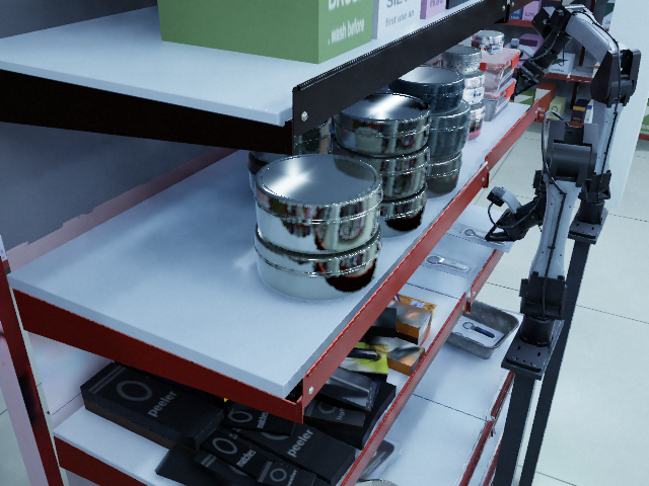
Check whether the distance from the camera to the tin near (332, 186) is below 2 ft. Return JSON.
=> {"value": false}
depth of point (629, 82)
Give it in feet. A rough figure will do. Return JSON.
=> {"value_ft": 5}
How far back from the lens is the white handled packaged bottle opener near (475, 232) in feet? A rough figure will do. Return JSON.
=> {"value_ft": 5}
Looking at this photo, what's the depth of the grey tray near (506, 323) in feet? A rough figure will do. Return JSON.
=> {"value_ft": 6}
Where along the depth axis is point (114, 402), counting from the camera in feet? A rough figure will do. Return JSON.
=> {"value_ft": 4}
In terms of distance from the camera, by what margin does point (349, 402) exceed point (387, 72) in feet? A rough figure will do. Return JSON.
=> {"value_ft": 1}
